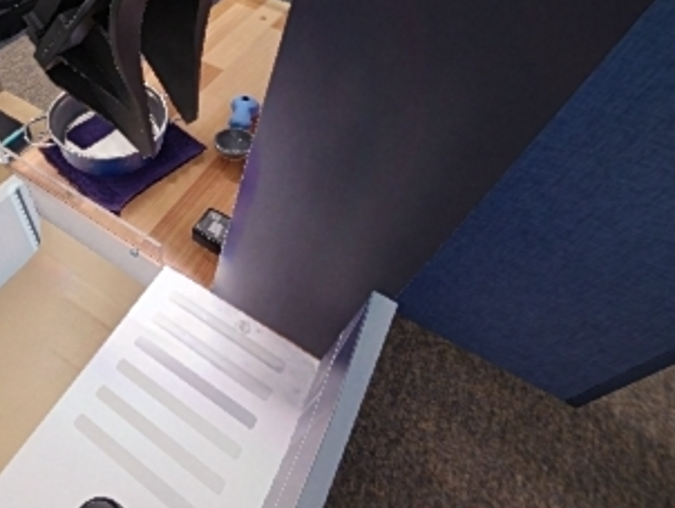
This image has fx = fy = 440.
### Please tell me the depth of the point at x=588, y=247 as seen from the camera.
around 70.8cm

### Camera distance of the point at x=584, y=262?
around 72.9cm

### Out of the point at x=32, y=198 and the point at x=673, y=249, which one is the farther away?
the point at x=673, y=249

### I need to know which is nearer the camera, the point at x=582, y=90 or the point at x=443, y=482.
the point at x=582, y=90

